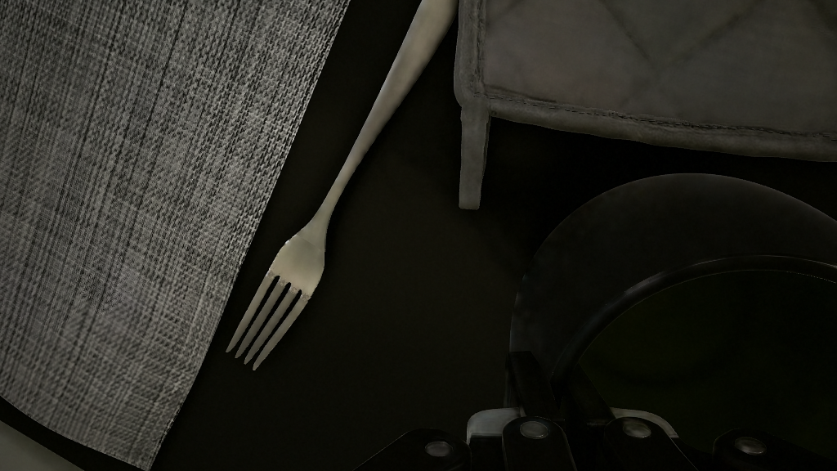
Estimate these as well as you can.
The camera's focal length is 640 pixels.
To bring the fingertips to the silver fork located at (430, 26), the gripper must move 2.5 cm to the left, 9.9 cm up and 11.0 cm forward.
